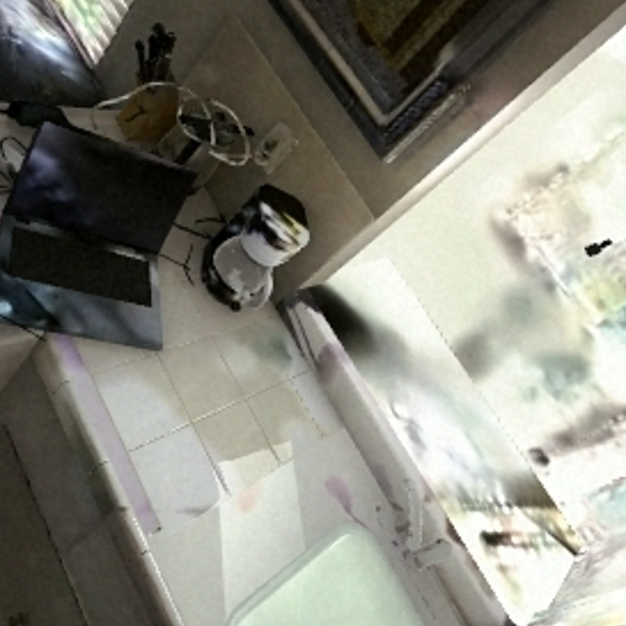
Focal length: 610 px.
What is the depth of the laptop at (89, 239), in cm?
115.2
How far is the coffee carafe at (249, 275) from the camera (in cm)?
142.3
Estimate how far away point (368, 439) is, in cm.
137.3
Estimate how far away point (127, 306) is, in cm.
121.4
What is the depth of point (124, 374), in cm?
114.1
